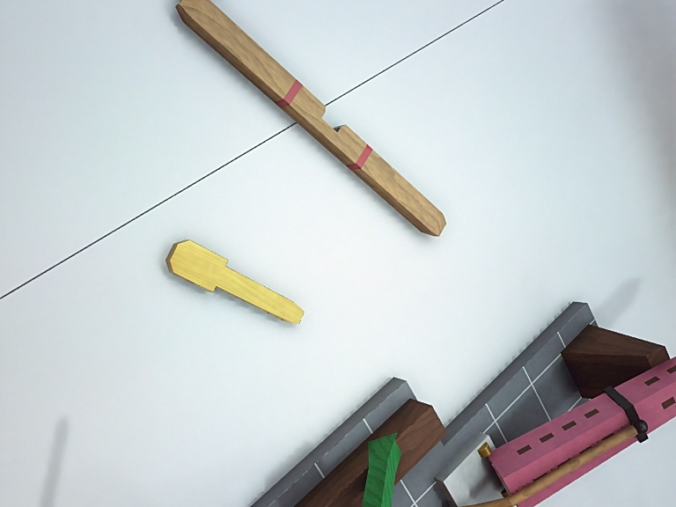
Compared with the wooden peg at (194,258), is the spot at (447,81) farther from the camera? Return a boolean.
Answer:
true
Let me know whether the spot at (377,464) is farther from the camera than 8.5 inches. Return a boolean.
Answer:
true
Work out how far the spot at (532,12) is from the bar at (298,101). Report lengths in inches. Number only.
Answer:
7
